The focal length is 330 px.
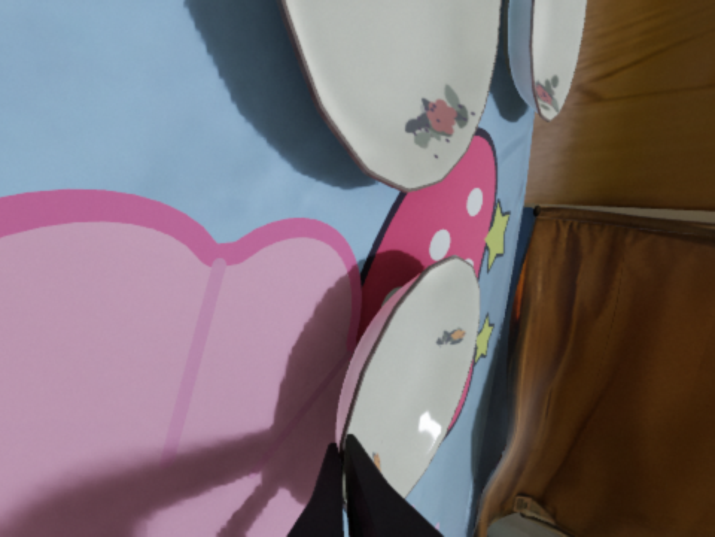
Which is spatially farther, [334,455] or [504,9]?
[504,9]

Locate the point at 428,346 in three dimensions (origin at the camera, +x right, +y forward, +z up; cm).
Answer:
(3.6, 17.7, -4.1)

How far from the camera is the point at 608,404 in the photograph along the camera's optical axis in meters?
0.36

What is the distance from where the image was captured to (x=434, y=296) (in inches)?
6.34

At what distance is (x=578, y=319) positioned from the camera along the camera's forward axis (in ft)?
1.08

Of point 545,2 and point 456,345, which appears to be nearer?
point 456,345

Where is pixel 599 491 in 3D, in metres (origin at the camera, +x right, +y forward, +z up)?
(0.266, 0.398, -0.249)

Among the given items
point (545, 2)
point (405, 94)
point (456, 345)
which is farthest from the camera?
point (545, 2)

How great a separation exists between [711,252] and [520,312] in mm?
150

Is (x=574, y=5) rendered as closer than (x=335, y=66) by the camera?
No

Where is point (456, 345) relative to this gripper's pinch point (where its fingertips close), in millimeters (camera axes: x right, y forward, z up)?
(59, 71, 23)

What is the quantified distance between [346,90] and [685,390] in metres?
0.41

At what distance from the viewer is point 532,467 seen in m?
0.39

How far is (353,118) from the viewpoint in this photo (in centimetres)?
10.0

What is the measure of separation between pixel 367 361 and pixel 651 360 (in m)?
0.36

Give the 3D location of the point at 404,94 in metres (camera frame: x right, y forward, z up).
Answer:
(0.017, 0.122, 0.063)

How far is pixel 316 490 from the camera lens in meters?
0.08

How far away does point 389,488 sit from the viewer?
0.08m

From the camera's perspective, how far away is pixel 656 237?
31.0 centimetres

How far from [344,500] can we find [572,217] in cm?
30.7

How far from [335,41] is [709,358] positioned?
40.3 cm

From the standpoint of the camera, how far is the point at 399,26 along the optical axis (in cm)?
11.3

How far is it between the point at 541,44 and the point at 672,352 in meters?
0.29

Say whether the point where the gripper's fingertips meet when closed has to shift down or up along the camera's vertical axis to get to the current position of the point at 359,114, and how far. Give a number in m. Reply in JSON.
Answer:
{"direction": "up", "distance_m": 0.114}

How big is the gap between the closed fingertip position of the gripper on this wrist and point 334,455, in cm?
1.5

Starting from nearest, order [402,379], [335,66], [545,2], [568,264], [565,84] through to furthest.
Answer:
[335,66] → [402,379] → [545,2] → [565,84] → [568,264]

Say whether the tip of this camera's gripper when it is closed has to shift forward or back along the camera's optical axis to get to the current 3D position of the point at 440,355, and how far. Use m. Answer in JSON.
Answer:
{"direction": "forward", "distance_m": 0.070}
